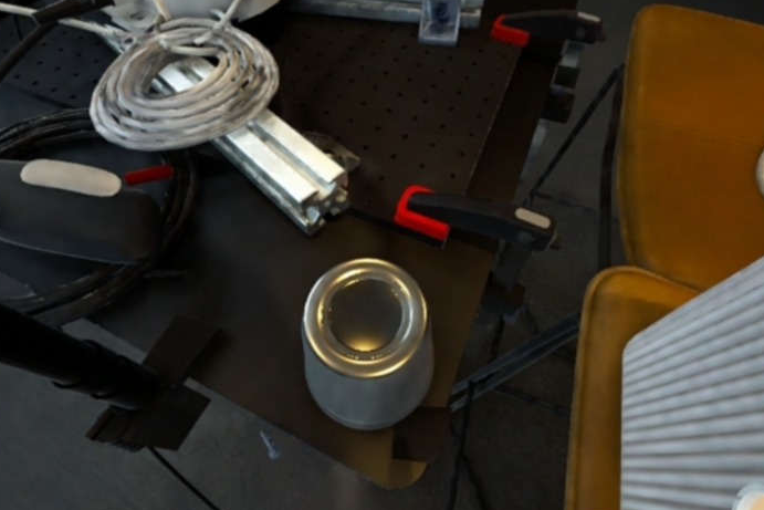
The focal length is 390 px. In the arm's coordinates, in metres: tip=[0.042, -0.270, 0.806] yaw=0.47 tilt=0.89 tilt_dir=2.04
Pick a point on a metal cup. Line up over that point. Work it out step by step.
Metal cup: at (380, 366)
Spot straight below the gripper: (378, 493)
Offset right in the image ≈ 0.006 m
Offset up in the image ≈ 0.041 m
Image right, in the arm's axes = (cos(yaw), sin(yaw)) = (cos(0.47), sin(0.47)) = (0.892, 0.453)
Image up, in the arm's axes = (-sin(yaw), cos(yaw)) = (-0.453, 0.892)
Move = offset right * image right + offset up * image up = 0.006 * (0.892, 0.453) + 0.041 * (-0.453, 0.892) = (-0.013, 0.039) m
Goal = tip + move = (0.042, -0.270) + (-0.013, 0.039) = (0.029, -0.231) m
Length of the move = sqrt((-0.013)^2 + 0.039^2) = 0.041 m
Lined up to begin with (within 0.02 m)? 0.041 >= 0.02, so no
